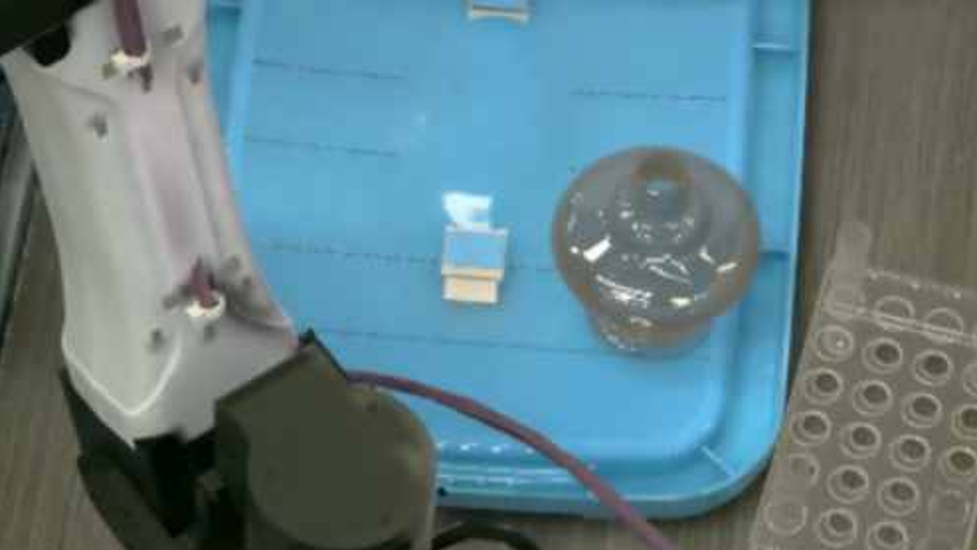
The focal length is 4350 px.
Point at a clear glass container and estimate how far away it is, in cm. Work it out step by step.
Pixel: (651, 250)
Endpoints: (587, 320), (718, 166)
Size in pixels = √((718 - 587)² + (320 - 166)²) = 202 px
True size ≈ 7.8 cm
Distance from the camera = focal length · true size / size in pixels = 4350 · 7.8 / 202 = 168.0 cm
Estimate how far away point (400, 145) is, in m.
1.665
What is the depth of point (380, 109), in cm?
167.4
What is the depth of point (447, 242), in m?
1.638
